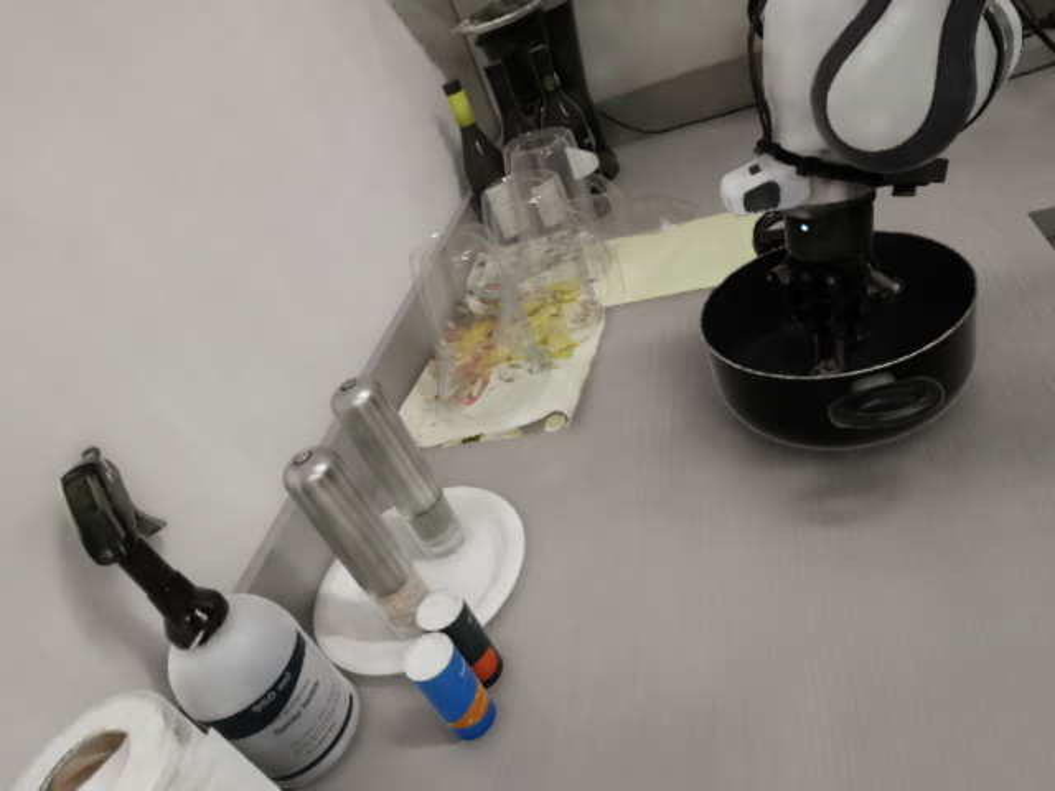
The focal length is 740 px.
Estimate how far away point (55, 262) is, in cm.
57.1
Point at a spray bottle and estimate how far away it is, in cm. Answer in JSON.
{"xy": [239, 689], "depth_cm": 54.1}
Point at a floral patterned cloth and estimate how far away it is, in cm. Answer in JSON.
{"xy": [417, 421], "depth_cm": 96.1}
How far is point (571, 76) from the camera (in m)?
1.369
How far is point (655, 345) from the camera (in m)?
0.925
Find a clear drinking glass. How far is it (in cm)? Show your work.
Pixel: (482, 345)
Edges: (476, 224), (509, 415)
Span in pixels = √((509 - 476)² + (415 - 224)²) = 194 px
Actual span ≈ 23.2 cm
Depth = focal length · actual span / span in pixels = 740 · 23.2 / 194 = 88.5 cm
